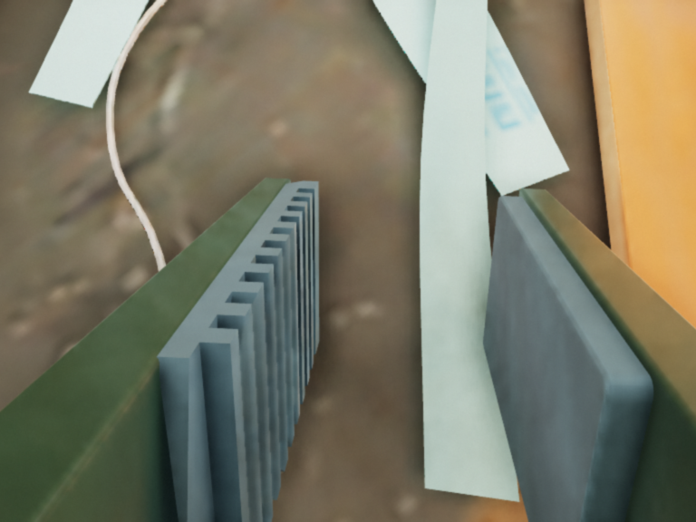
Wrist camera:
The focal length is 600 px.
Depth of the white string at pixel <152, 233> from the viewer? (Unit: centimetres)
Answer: 10.1 centimetres.
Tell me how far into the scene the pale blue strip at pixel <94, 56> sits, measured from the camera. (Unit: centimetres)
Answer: It's roughly 11.3 centimetres from the lens.
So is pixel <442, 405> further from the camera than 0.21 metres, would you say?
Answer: no
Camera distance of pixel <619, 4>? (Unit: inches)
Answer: Maybe 4.1 inches.
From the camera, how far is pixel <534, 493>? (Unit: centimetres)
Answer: Close to 5.3 centimetres.
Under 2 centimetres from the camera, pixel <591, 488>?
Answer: no
